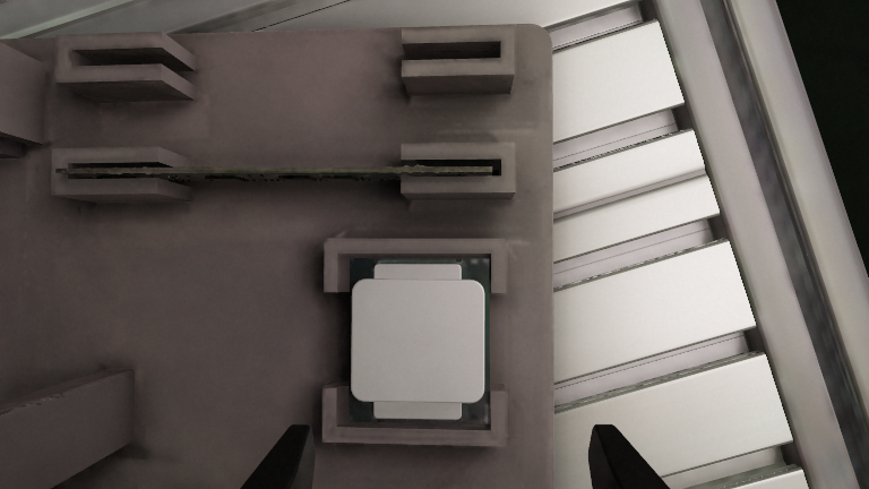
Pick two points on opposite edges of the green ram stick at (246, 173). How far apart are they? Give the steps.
True span: about 13.2 cm
Edge pixels: (71, 175), (491, 171)
Span in pixels = sqrt((491 - 71)^2 + (175 - 171)^2) = 420 px
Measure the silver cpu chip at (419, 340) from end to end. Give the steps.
True span: about 5.2 cm
Edge pixels: (419, 258), (419, 423)
Span in pixels = 423 - 258 = 165 px
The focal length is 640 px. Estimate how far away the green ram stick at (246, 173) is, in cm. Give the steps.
Distance from the camera = focal length * true span / span in pixels = 640 * 13.2 / 420 = 20.1 cm
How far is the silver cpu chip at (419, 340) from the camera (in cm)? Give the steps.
Distance from the camera = focal length * true span / span in pixels = 640 * 5.2 / 165 = 20.2 cm
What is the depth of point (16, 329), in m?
0.227
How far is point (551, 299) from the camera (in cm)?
21.4
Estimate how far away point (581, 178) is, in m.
0.224
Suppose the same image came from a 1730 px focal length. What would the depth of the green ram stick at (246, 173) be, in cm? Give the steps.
Distance from the camera = focal length * true span / span in pixels = 1730 * 13.2 / 420 = 54.4 cm
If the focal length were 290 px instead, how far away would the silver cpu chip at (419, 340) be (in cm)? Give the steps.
Distance from the camera = focal length * true span / span in pixels = 290 * 5.2 / 165 = 9.1 cm
